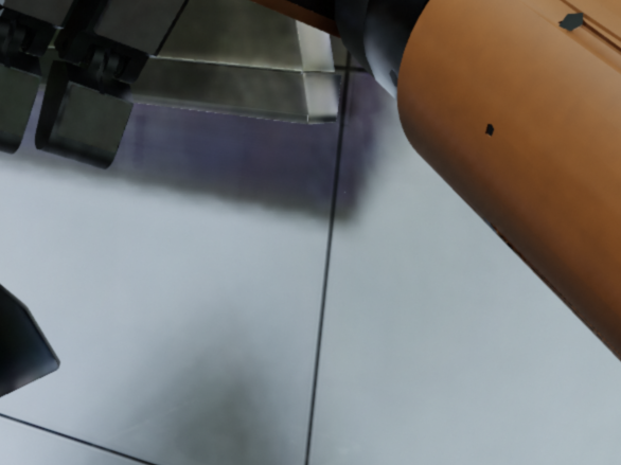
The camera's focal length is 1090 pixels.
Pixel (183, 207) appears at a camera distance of 75.9 cm.
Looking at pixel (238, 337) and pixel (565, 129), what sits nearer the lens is pixel (565, 129).
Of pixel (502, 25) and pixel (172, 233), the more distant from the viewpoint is pixel (172, 233).
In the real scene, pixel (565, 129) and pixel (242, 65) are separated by 49.7 cm, point to point.
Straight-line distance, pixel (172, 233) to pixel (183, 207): 2.2 cm.
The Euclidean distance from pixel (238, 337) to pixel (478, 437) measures 17.6 cm.
